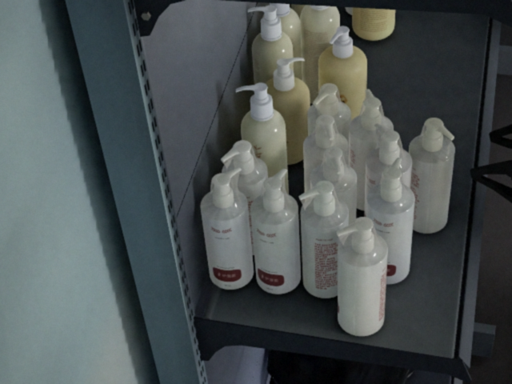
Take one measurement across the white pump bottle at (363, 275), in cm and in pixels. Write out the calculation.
Actual size ≈ 5.8 cm
Edge pixels: (337, 276), (386, 275)
Size in the image = √((386 − 337)² + (276 − 275)²) = 49 px
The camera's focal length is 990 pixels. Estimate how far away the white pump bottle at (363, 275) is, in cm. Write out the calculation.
Depth = focal length × actual size / size in the image = 990 × 5.8 / 49 = 117.2 cm
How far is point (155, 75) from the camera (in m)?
1.034
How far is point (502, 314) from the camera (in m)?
2.688
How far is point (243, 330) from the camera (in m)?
1.267
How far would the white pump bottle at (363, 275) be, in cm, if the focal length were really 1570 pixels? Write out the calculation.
Depth = focal length × actual size / size in the image = 1570 × 5.8 / 49 = 185.8 cm
